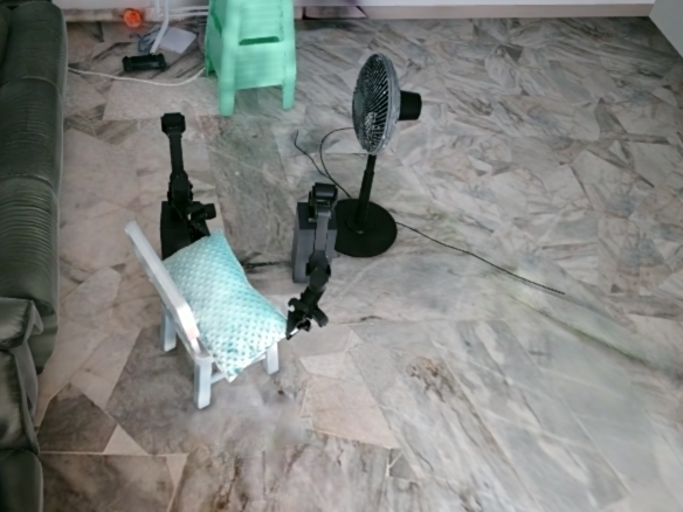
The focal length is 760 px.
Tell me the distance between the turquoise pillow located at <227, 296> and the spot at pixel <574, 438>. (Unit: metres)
1.34 meters

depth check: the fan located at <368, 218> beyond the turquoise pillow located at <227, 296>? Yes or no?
yes

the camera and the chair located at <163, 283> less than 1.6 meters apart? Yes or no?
no

